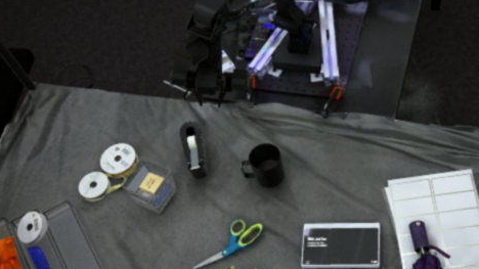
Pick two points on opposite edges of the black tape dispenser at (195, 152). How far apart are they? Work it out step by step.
Real size: about 16.2 cm
Edge pixels: (188, 121), (202, 177)
Size in the image = sqrt((202 - 188)^2 + (177 - 121)^2) = 58 px
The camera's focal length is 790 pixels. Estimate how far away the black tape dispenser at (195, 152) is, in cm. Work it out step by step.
Depth = focal length * real size / size in the image = 790 * 16.2 / 58 = 220.7 cm
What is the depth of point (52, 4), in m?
3.64
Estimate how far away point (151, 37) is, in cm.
345.0
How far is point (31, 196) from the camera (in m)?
2.18
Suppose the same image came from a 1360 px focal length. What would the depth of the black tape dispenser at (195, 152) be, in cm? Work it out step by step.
Depth = focal length * real size / size in the image = 1360 * 16.2 / 58 = 379.9 cm
